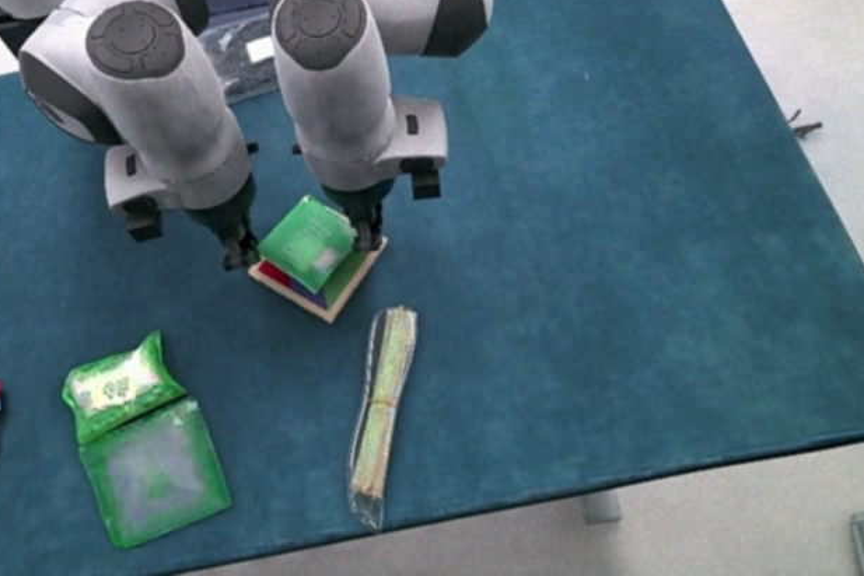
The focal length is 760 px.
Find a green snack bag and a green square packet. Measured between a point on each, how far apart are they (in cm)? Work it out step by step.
Green snack bag: pixel (133, 471), depth ≈ 79.1 cm
Green square packet: pixel (307, 261), depth ≈ 84.1 cm
Difference in the image plane ≈ 28.1 cm
Depth difference = 84.1 - 79.1 = 5.0 cm
Straight-line distance = sqrt(difference in the image plane^2 + depth difference^2) = sqrt(28.1^2 + 5.0^2) = 28.5 cm
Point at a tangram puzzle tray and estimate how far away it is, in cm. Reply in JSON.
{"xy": [326, 317], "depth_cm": 84.0}
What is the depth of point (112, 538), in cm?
76.5
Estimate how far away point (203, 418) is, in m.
0.81
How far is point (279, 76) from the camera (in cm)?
58.0
